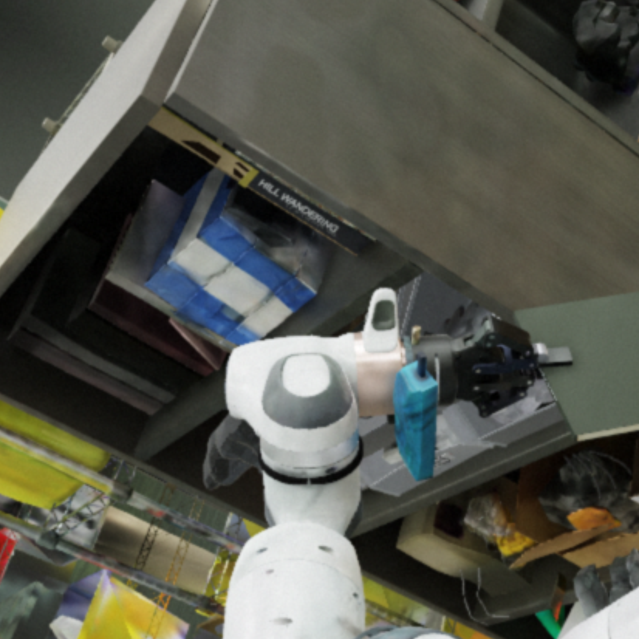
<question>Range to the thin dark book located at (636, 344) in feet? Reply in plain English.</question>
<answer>I'd say 4.1 feet.</answer>
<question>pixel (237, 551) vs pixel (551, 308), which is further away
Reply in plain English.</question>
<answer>That would be pixel (237, 551).</answer>
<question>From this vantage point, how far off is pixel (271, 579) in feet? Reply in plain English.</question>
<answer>Depth: 3.0 feet.</answer>
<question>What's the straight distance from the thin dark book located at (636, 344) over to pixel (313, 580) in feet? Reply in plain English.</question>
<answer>Close to 1.7 feet.</answer>
